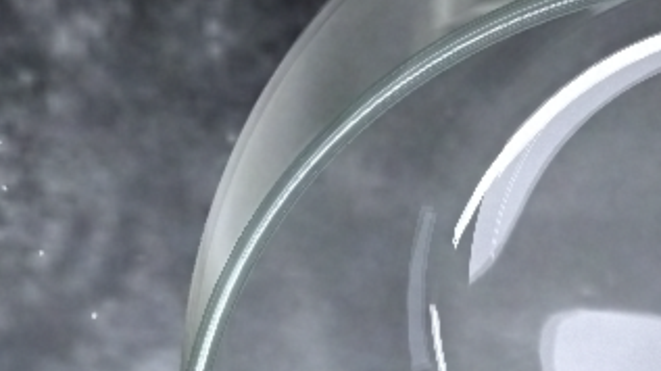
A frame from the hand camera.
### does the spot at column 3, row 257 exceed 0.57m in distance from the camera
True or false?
False.

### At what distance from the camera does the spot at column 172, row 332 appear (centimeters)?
22.9cm.

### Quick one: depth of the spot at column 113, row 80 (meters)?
0.226m.

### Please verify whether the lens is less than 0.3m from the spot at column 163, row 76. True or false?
True.

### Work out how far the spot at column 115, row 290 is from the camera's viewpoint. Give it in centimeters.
23.1cm.

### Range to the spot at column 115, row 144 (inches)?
8.9in.

